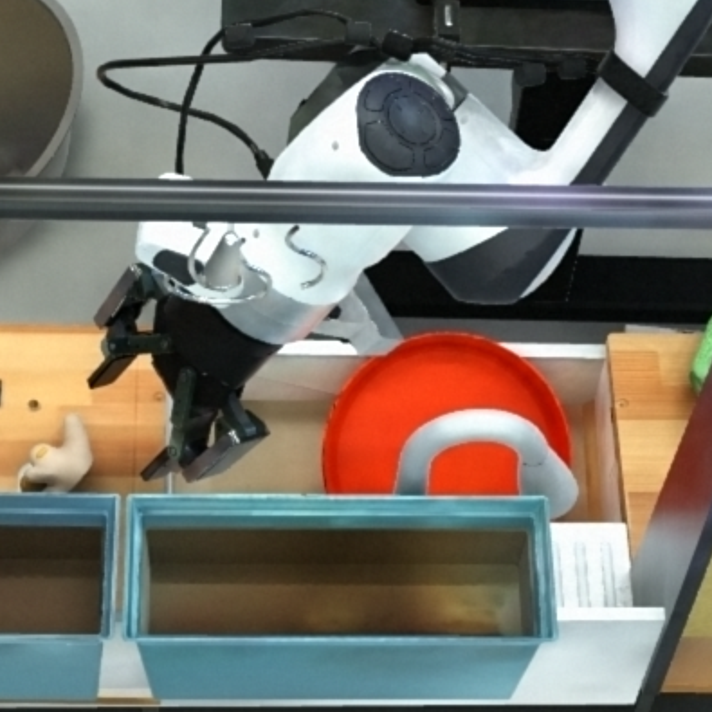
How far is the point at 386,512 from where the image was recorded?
4.647 feet

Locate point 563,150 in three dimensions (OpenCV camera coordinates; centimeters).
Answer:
(12.5, -12.4, 137.8)

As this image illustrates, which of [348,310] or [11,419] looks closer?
[348,310]

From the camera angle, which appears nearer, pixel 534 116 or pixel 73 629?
pixel 73 629

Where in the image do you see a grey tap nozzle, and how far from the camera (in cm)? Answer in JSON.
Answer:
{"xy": [547, 476], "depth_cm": 142.4}

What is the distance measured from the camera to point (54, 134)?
2.363 m

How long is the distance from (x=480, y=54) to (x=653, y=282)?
957mm

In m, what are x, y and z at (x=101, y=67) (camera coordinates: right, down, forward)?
(-0.163, -0.185, 1.467)

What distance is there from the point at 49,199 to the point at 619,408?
654 mm

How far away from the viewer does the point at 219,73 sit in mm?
2554

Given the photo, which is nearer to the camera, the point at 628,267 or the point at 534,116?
the point at 534,116

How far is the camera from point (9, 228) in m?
2.380

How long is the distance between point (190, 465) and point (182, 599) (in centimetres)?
9.3

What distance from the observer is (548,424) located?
1.689m

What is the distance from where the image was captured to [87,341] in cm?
166.1

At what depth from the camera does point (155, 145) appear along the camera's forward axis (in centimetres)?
249.4

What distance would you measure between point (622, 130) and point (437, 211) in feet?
0.916

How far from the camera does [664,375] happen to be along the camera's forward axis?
167.0 cm
